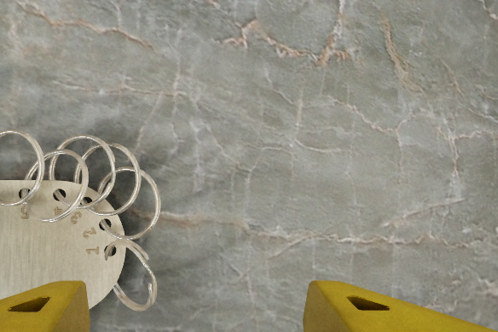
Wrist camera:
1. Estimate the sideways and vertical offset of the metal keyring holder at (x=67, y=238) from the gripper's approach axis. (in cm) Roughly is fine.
left: 4 centimetres, down: 3 centimetres
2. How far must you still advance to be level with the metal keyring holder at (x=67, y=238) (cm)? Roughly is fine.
about 5 centimetres
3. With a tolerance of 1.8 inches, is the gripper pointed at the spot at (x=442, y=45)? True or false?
false
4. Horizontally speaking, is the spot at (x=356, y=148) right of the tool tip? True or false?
true
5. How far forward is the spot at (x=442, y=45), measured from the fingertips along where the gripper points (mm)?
about 112 millimetres
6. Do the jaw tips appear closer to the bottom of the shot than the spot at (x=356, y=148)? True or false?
true
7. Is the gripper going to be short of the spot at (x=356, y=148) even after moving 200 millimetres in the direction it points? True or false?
false
